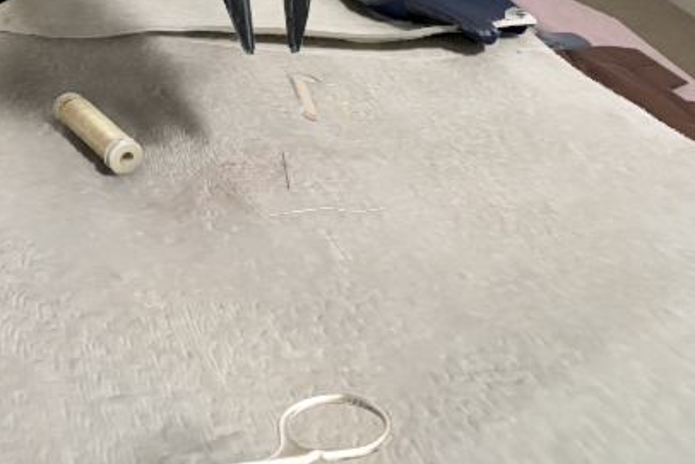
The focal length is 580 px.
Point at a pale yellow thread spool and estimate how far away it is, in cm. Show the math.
Pixel: (76, 113)
Edge pixels: (61, 96), (135, 167)
Size in pixels = sqrt((135 - 61)^2 + (167 - 96)^2) = 103 px
Actual size: about 5.4 cm
Depth = focal length * actual size / size in pixels = 580 * 5.4 / 103 = 30.4 cm
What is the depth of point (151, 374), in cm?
20.4
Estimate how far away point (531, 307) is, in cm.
26.6
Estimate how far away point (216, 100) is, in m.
0.35
